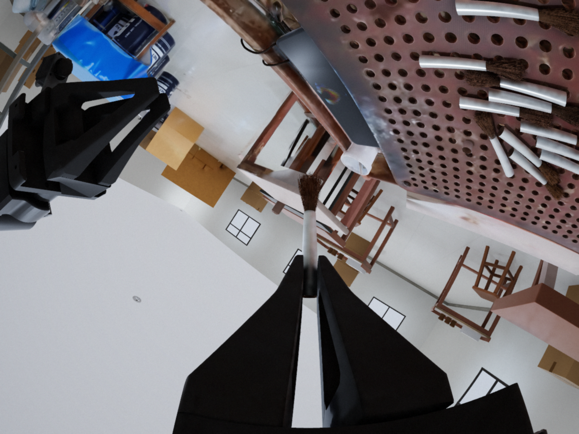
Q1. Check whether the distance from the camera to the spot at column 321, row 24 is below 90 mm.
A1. no

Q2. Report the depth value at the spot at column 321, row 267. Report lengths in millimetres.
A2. 92 mm

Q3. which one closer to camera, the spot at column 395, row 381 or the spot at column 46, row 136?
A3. the spot at column 395, row 381

